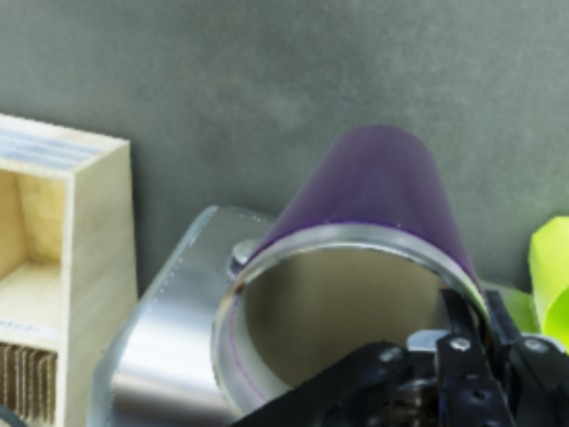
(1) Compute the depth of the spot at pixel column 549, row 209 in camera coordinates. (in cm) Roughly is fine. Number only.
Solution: 40
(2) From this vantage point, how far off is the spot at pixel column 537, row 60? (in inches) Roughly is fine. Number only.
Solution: 14
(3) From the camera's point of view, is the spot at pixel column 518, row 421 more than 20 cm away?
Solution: no
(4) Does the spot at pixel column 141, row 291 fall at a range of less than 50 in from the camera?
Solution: yes
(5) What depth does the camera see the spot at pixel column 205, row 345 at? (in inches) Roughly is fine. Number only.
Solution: 12
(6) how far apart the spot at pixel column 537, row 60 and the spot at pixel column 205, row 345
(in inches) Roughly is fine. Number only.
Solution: 12
